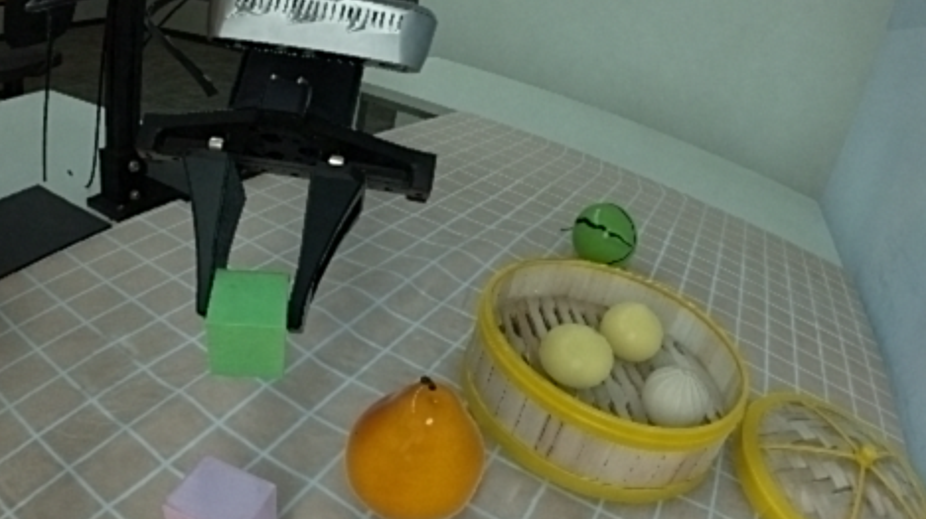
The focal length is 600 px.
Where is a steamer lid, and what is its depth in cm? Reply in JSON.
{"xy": [865, 512], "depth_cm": 36.8}
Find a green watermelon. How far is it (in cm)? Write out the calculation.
Location: (605, 222)
Edges: (582, 211), (628, 262)
Apparent span = √((628 − 582)² + (262 − 211)²) = 69 px
Actual span ≈ 7.6 cm
Distance = focal length × actual span ÷ apparent span = 600 × 7.6 ÷ 69 = 66.1 cm
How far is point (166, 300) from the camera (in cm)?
45.8
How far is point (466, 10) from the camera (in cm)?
163.1
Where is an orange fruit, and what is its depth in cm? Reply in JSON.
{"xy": [437, 446], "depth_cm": 29.3}
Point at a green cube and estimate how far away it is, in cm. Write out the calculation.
Location: (261, 296)
Edges: (243, 376), (249, 270)
Apparent span = √((249 − 243)² + (376 − 270)²) = 106 px
Actual span ≈ 4.6 cm
Distance = focal length × actual span ÷ apparent span = 600 × 4.6 ÷ 106 = 26.0 cm
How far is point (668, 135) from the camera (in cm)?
152.6
